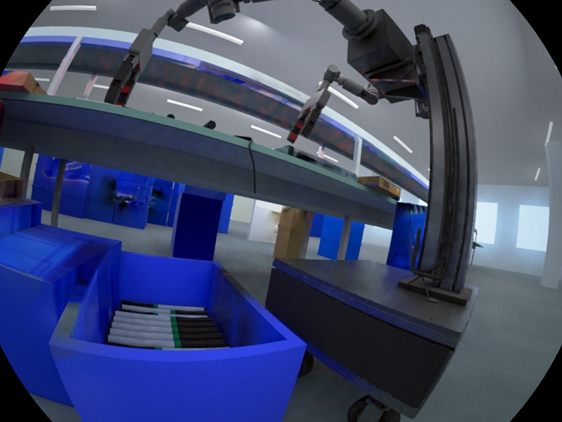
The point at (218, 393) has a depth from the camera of 24.8 cm.
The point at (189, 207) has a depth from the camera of 177.3 cm.
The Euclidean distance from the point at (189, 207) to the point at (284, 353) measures 169.8 cm.
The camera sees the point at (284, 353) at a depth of 31.0 cm.
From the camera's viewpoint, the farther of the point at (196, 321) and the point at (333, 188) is the point at (333, 188).
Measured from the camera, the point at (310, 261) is 65.3 cm away.
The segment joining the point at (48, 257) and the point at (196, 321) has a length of 46.9 cm.
